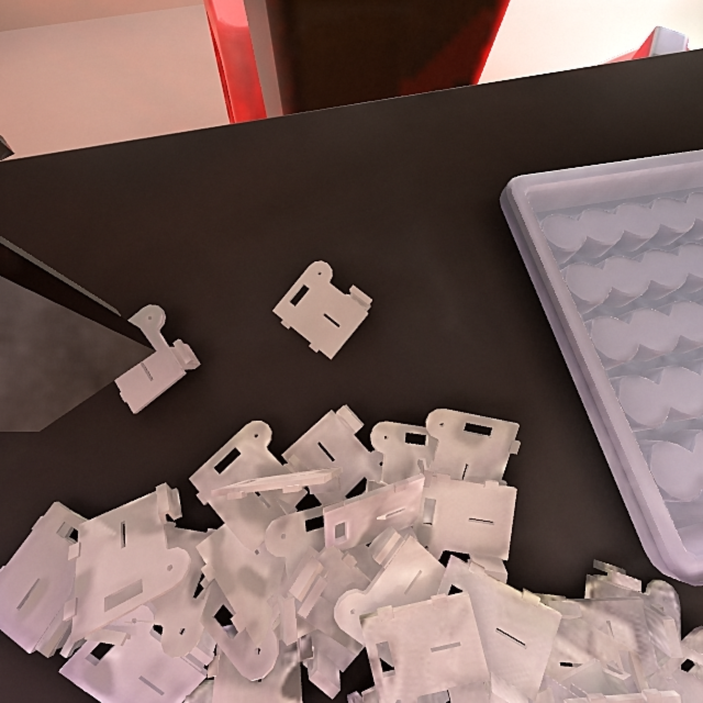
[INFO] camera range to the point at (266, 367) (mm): 79
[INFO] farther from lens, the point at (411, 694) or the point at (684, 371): point at (684, 371)
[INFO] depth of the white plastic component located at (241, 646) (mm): 53
